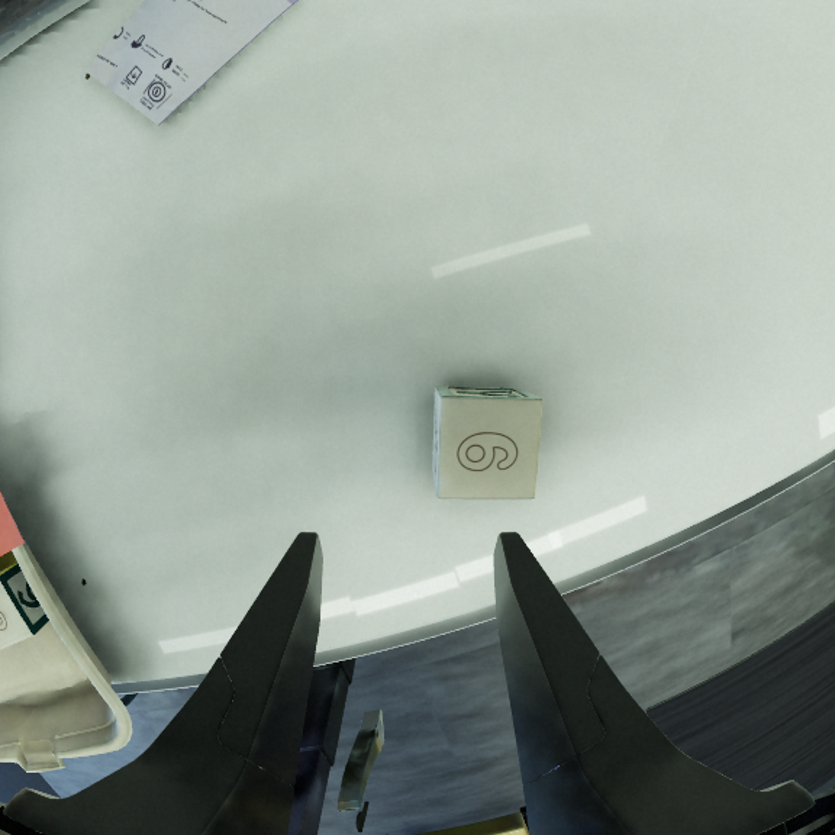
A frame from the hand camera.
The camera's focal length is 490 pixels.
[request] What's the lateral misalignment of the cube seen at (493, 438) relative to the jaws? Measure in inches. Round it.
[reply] right 1
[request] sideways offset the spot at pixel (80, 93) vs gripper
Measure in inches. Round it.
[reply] left 6
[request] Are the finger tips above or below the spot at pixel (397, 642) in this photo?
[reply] Above.
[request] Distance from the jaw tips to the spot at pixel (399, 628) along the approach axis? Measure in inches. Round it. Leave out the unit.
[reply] 1
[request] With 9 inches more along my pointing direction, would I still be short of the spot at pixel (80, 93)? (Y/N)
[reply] N.
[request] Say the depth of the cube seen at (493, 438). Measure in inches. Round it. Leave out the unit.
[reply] 5
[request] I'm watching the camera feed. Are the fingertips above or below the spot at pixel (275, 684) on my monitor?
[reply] Above.
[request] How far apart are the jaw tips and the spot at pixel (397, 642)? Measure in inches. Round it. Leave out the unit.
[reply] 6
